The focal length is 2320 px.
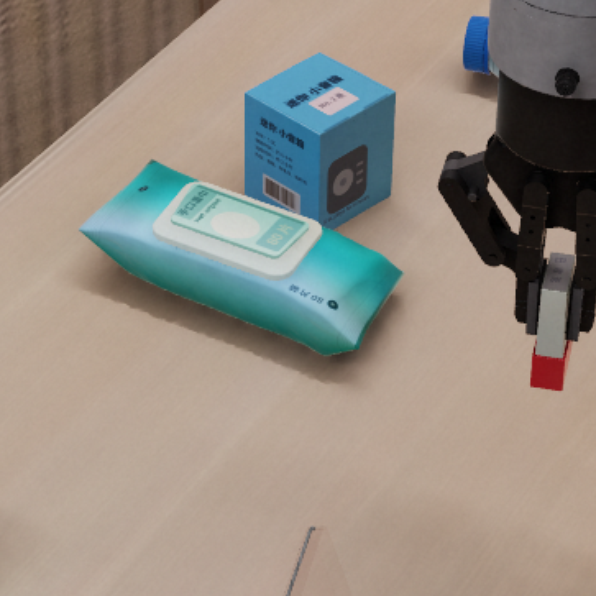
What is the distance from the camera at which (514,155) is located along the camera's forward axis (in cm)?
115.4

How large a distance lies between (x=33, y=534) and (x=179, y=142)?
387mm

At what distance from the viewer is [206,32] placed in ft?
5.58

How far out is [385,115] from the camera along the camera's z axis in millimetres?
1498

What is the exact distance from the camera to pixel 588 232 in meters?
1.17

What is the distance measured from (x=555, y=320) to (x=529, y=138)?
0.13 m

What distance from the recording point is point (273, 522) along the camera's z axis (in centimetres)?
130.4

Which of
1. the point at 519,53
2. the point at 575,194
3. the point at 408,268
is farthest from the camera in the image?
the point at 408,268

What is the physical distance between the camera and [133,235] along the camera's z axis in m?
1.44

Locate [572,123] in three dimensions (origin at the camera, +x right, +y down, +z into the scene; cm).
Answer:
(13.0, -8.3, 110.3)

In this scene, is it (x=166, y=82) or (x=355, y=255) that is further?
(x=166, y=82)

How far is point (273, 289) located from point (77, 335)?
127 mm

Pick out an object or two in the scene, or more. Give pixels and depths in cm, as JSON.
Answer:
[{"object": "small blue box", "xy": [337, 142], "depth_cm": 147.3}]

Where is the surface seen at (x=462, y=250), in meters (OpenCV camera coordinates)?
(0.106, -0.031, 1.500)

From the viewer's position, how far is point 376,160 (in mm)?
1514

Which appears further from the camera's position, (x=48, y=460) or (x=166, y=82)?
(x=166, y=82)

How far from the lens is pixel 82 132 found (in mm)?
1599

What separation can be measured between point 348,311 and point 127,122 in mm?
291
